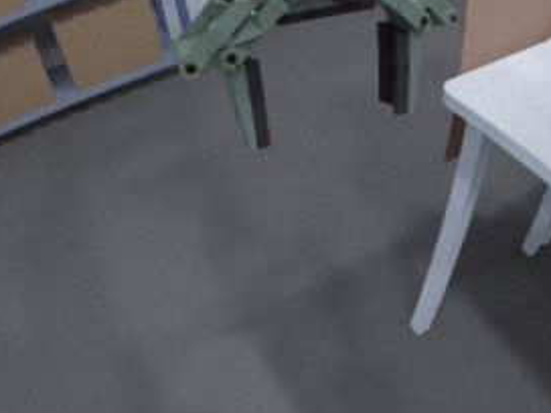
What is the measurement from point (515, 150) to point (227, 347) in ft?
2.965

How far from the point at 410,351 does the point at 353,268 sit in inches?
12.50

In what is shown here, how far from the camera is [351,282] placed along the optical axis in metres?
1.399

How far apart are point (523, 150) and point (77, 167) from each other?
1710 mm

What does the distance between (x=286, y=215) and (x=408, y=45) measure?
1.365m

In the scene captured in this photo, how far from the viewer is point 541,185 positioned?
163.4cm

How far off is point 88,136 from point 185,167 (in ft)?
1.839

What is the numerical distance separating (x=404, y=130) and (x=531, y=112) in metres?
1.202

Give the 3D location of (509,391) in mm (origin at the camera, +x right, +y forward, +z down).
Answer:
(649, 1117, 473)

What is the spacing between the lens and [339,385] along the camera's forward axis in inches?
46.13

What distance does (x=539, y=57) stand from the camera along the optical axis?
82.7 cm

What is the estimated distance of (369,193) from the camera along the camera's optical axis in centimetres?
165.5

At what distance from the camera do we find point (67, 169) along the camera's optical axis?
186.4 centimetres

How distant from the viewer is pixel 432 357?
1.210m

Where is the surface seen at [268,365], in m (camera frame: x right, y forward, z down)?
(-0.007, 1.222, 0.419)

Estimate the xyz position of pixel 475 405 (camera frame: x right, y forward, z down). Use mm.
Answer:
(541, 1101, 497)

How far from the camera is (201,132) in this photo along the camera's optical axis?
6.455ft

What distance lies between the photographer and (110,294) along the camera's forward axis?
140.0 centimetres
